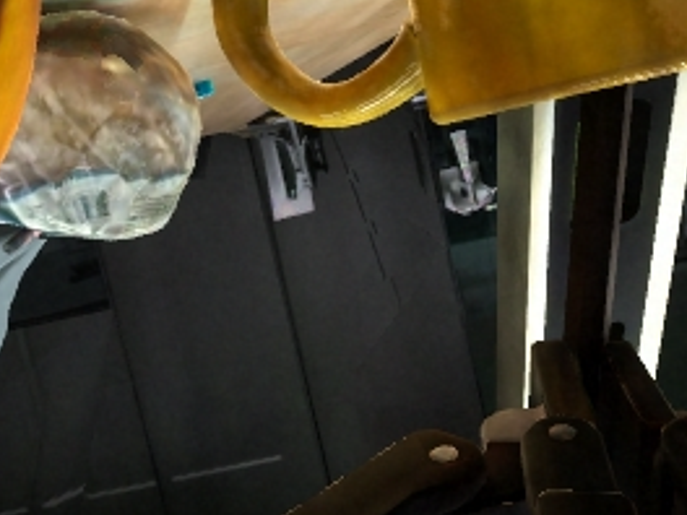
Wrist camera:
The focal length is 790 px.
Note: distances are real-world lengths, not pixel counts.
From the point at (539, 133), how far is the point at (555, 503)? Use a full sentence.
The distance separating the point at (539, 133) and the point at (555, 503) is roughly 0.088 metres.
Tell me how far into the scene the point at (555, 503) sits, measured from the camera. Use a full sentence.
The estimated depth of the point at (555, 503) from the camera is 0.092 metres.
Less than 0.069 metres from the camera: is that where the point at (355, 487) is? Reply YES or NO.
NO
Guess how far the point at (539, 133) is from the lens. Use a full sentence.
Seen from the camera, the point at (539, 133) lies at a depth of 0.159 metres.
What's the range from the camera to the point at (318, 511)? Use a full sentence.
The estimated depth of the point at (318, 511) from the camera is 0.101 metres.
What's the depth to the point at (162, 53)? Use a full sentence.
Seen from the camera, the point at (162, 53) lies at a depth of 0.414 metres.
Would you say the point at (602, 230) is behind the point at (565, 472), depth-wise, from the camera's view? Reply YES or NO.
YES
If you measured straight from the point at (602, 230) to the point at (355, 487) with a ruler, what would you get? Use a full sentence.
The distance of the point at (602, 230) from the point at (355, 487) is about 0.069 metres.
